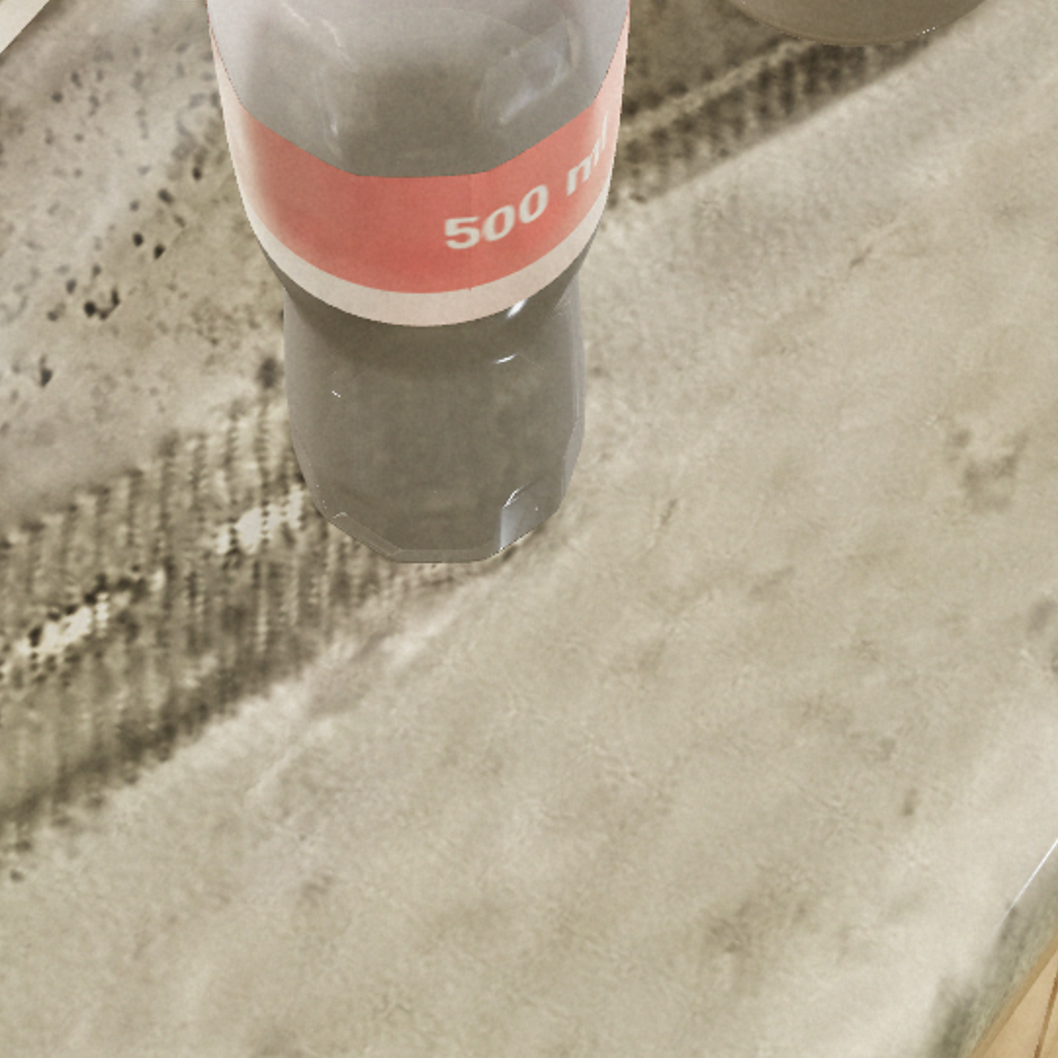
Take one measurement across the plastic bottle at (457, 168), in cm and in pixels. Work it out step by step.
Real size ≈ 5.6 cm
Endpoints: (237, 181), (613, 160)
Size in pixels = sqrt((613 - 237)^2 + (181 - 160)^2) = 377 px
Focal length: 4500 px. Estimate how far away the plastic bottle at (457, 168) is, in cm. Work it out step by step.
Depth = focal length * real size / size in pixels = 4500 * 5.6 / 377 = 66.8 cm
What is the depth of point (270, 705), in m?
0.750
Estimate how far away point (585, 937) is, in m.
0.728
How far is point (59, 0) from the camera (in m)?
0.821
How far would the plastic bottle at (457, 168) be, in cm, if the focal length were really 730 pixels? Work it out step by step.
Depth = focal length * real size / size in pixels = 730 * 5.6 / 377 = 10.8 cm
